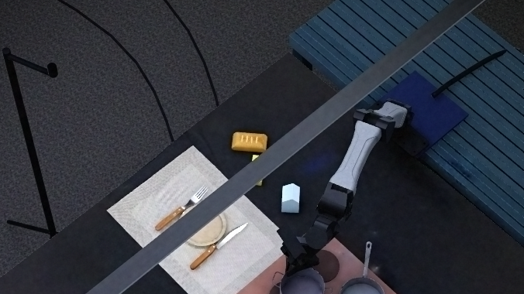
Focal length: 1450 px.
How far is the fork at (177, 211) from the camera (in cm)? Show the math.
Physical size ~ 18.5 cm
Edge pixels: (156, 230), (206, 188)
Size in pixels = sqrt((206 - 156)**2 + (230 - 188)**2) = 65 px
Depth = focal length * physical size / size in pixels = 1450 * 18.5 / 65 = 412.7 cm
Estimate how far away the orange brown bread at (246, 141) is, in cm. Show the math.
Physical size ~ 9.5 cm
Edge pixels: (232, 140), (266, 143)
Size in pixels = sqrt((266 - 232)**2 + (143 - 140)**2) = 34 px
Depth = focal length * physical size / size in pixels = 1450 * 9.5 / 34 = 405.1 cm
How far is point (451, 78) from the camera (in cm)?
417.0
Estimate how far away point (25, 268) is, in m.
3.882
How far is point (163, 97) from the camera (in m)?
5.143
